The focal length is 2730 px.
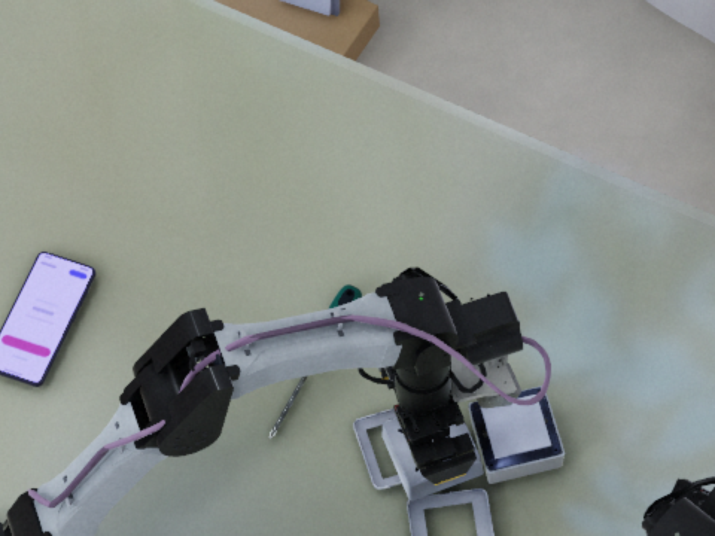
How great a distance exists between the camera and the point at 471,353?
2.736 m

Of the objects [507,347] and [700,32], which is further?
[700,32]

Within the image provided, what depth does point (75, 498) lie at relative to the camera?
273.9 cm

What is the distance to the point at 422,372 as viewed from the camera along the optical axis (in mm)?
2700

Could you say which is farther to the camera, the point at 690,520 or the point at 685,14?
the point at 685,14

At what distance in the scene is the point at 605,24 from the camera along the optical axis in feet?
13.561

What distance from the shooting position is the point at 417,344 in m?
2.658

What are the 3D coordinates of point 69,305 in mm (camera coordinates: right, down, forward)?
(-325, 43, 3077)

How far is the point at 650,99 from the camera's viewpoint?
406.7 cm

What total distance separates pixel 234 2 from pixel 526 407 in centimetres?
134.9

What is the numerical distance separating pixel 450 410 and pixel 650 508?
19.31 inches

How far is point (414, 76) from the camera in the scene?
410.6 cm

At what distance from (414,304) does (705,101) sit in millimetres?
1496

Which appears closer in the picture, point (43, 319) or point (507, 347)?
point (507, 347)

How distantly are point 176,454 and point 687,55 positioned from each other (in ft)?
5.468

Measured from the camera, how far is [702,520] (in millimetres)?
2336

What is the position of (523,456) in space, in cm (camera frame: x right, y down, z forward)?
(17.8, 20.2, 293.1)
